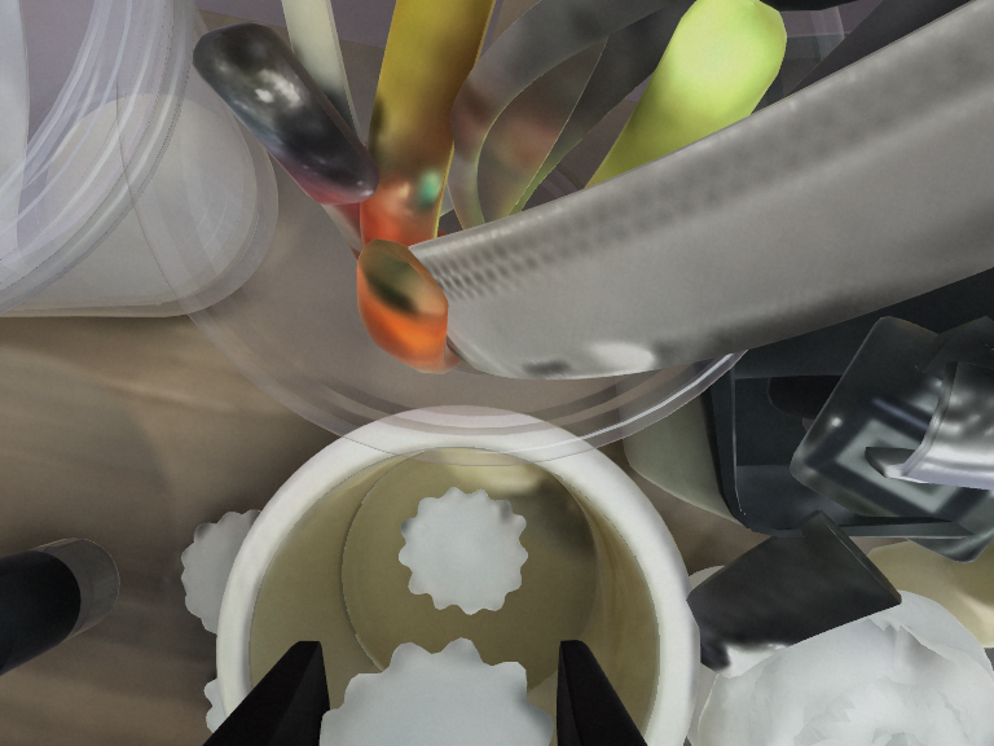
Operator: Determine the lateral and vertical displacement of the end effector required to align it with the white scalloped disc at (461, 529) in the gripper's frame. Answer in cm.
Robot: left 0.2 centimetres, then down 4.2 centimetres
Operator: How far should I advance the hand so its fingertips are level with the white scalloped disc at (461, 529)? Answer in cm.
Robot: 8.1 centimetres
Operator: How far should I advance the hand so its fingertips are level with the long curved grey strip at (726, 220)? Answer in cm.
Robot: 0.8 centimetres
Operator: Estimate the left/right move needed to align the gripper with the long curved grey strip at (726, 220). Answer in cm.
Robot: right 3.1 centimetres
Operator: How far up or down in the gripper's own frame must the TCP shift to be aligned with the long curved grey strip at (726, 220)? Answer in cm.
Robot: up 5.8 centimetres
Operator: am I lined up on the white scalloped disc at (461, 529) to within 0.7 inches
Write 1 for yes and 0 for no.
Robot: 0
